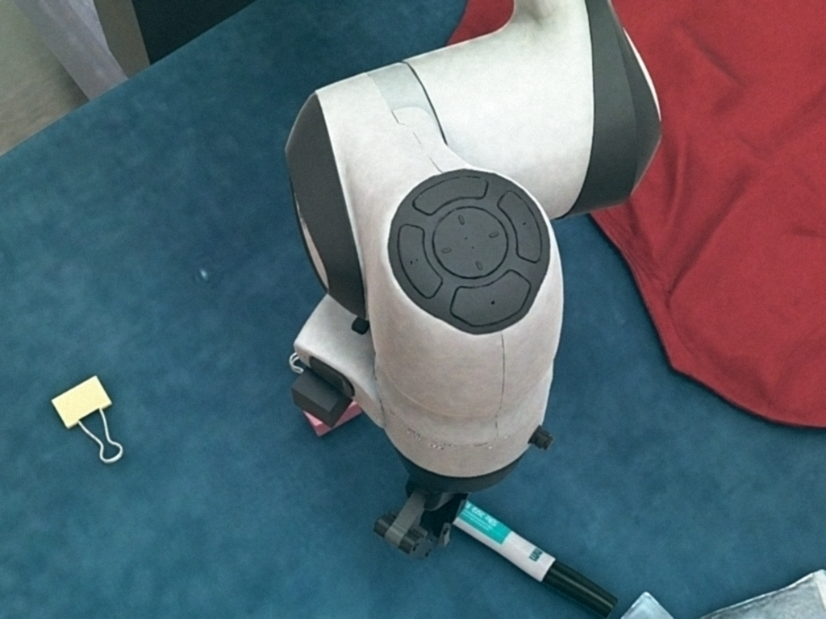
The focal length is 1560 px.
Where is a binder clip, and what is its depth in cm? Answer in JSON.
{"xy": [70, 407], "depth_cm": 101.3}
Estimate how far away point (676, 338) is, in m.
1.026
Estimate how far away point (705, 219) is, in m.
1.069
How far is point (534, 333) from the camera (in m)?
0.669
